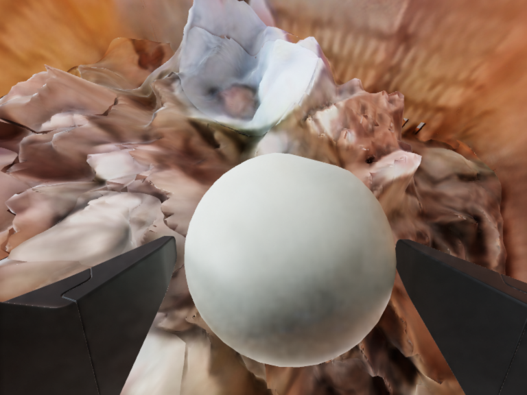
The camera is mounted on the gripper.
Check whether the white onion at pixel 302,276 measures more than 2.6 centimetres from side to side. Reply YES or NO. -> YES.
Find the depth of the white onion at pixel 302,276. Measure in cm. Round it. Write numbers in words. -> Seven centimetres.
